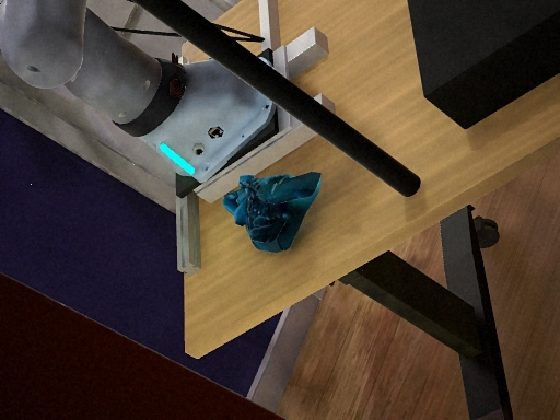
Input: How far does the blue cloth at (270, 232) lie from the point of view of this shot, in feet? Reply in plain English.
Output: The blue cloth at (270, 232) sits about 5.9 ft away.
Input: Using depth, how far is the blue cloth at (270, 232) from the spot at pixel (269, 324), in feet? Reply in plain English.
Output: About 3.9 ft apart.
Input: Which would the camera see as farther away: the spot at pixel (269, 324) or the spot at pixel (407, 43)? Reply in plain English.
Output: The spot at pixel (269, 324) is further away.
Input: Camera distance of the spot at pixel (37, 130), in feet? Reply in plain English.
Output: The depth is 8.4 ft.
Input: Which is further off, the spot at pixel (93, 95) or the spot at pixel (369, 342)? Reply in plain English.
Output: The more distant is the spot at pixel (369, 342).
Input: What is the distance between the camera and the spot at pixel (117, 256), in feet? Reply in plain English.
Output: The camera is 8.9 ft from the spot at pixel (117, 256).
